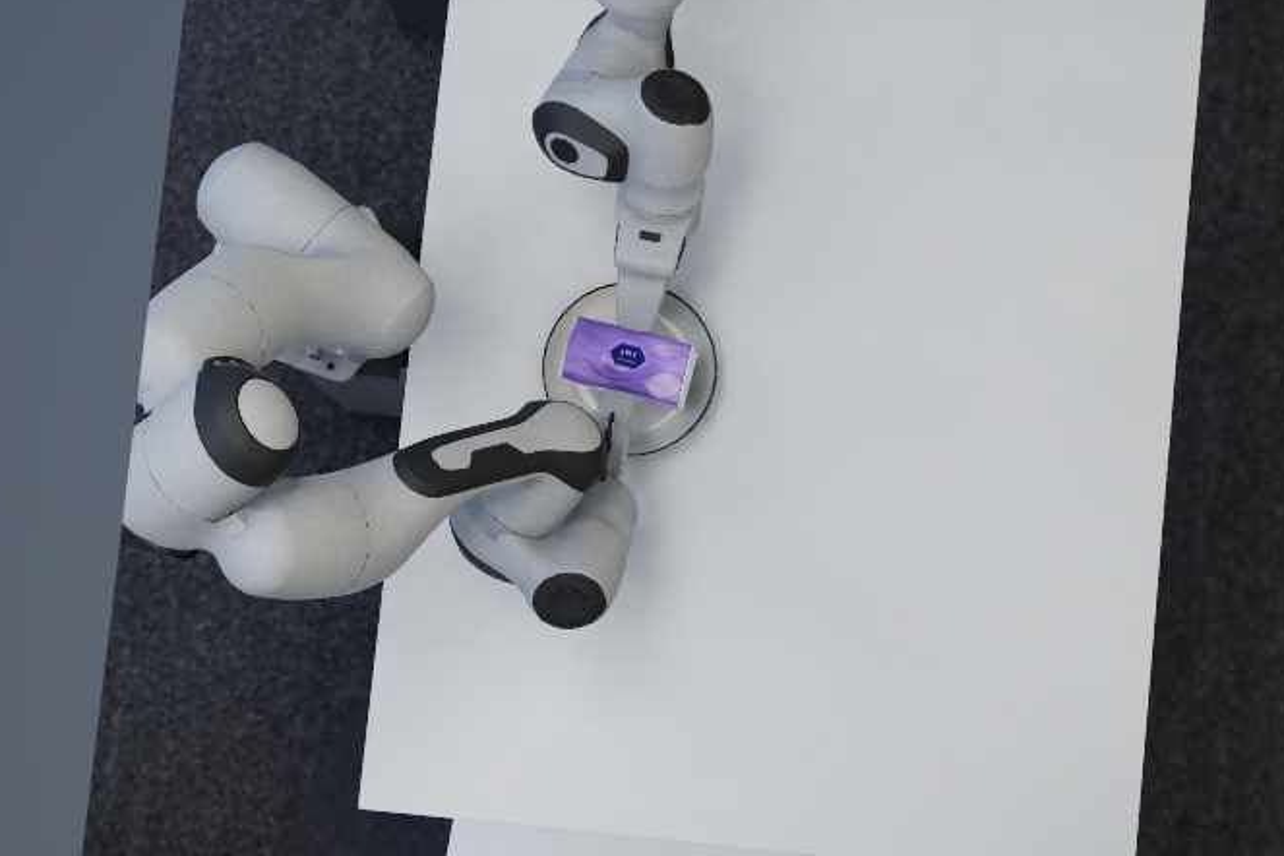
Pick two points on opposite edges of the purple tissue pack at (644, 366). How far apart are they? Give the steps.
Real size ≈ 13.1 cm
Opposite edges: (565, 345), (691, 379)
Size in the image = √((691 - 565)² + (379 - 345)²) = 131 px
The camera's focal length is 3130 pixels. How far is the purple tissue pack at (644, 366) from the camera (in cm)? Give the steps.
Depth = focal length × real size / size in the image = 3130 × 13.1 / 131 = 313.0 cm
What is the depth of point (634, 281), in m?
3.119
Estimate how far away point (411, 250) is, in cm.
332.3
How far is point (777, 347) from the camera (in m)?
3.281
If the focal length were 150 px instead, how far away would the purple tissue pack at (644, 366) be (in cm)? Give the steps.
Depth = focal length × real size / size in the image = 150 × 13.1 / 131 = 15.0 cm
